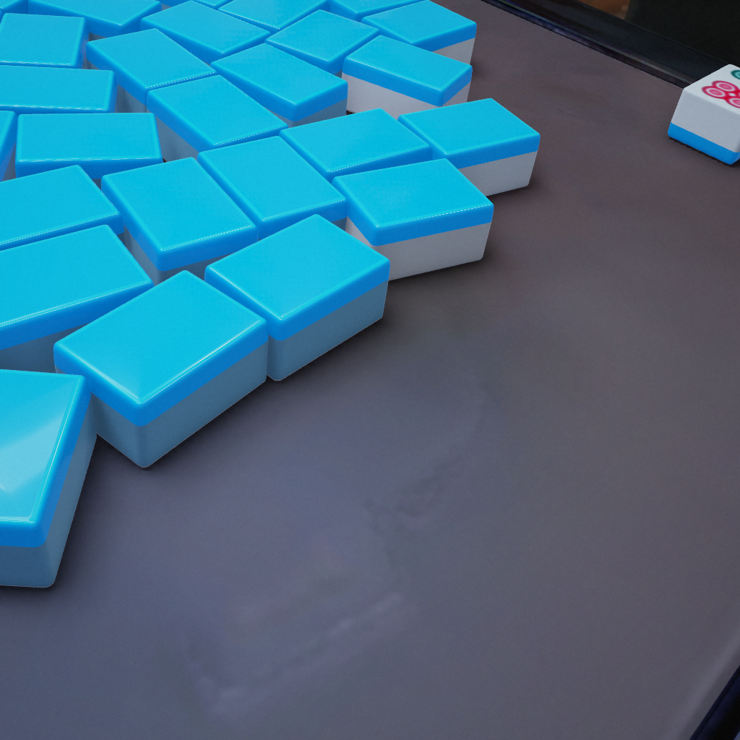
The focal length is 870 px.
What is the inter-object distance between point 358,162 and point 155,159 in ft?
0.24

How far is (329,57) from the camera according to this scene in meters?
0.40

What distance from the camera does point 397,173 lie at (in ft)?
1.07

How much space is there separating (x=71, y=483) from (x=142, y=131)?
15.8cm

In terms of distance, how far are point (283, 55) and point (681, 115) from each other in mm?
193

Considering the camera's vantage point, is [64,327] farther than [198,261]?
No

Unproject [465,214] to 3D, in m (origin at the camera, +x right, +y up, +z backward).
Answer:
(0.035, 0.056, -0.316)

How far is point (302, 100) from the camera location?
361mm

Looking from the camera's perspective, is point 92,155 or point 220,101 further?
point 220,101

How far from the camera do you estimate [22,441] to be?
8.41 inches

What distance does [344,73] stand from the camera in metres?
0.40

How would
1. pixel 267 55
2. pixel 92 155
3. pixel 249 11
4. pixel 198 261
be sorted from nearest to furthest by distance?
1. pixel 198 261
2. pixel 92 155
3. pixel 267 55
4. pixel 249 11

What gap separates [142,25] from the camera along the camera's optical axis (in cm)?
40.2

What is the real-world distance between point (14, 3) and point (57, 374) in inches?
9.84

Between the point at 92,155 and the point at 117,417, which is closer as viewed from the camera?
the point at 117,417

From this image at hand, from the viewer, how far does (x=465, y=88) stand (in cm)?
40.8

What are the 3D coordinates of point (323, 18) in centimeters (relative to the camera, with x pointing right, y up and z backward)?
(-2.3, 17.2, -42.6)

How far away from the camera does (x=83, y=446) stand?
233mm

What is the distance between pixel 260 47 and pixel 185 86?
0.05 meters

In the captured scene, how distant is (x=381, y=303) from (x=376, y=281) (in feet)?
0.04

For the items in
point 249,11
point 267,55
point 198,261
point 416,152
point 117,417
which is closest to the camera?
point 117,417

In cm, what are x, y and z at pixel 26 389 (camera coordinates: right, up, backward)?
(-8.9, -0.5, -22.6)

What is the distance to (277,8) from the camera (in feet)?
1.41
